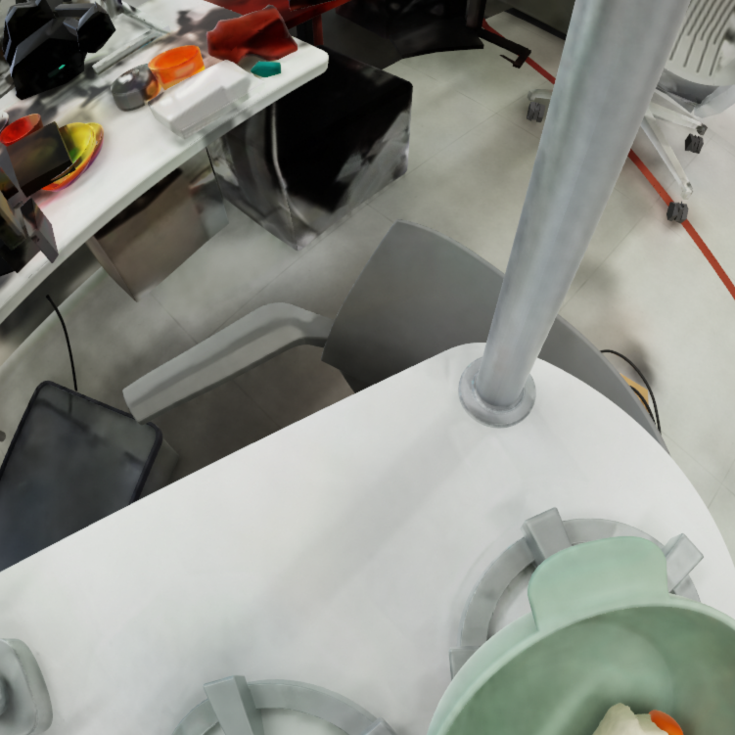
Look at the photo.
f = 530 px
The picture puts pixel (622, 139) at a depth of 118 mm.
The picture puts pixel (232, 30) at a depth of 762 mm.
The picture puts pixel (567, 656) at a depth of 159 mm.
The picture puts pixel (440, 708) at a depth of 128 mm.
The picture puts pixel (542, 632) at a depth of 120 mm.
The picture puts pixel (540, 574) at a depth of 125 mm.
